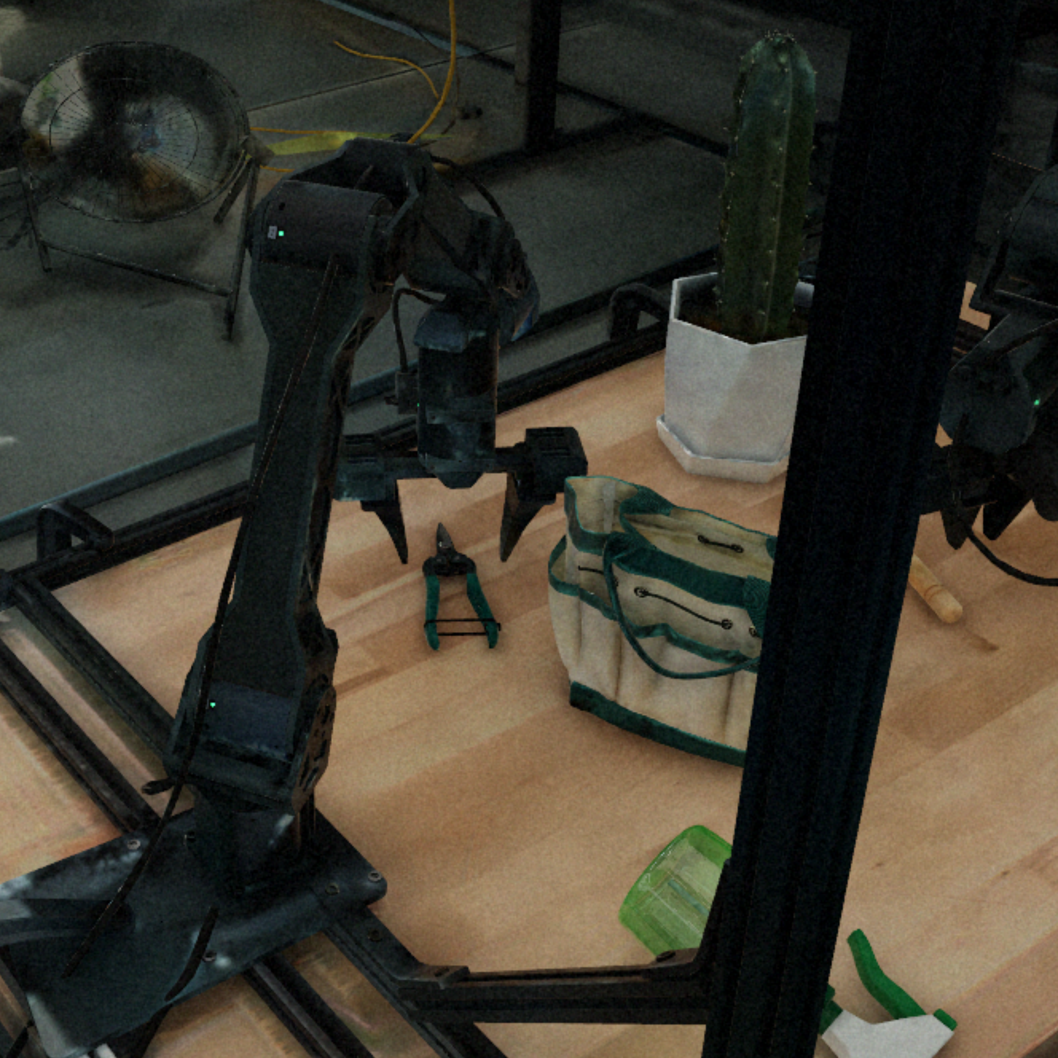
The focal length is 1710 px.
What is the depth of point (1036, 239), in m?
1.11
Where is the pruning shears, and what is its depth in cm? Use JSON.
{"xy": [446, 545], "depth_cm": 135.7}
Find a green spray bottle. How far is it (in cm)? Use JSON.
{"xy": [923, 1036], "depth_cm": 93.5}
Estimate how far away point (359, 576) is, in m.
1.34
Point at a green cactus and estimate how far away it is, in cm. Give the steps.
Location: (765, 289)
Edge pixels: (752, 337), (778, 33)
Apparent span = sqrt((778 - 752)**2 + (337 - 33)**2) = 305 px
True span ~ 25.0 cm
Depth = focal length * true span / apparent span = 1710 * 25.0 / 305 = 140.2 cm
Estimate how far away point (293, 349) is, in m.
0.95
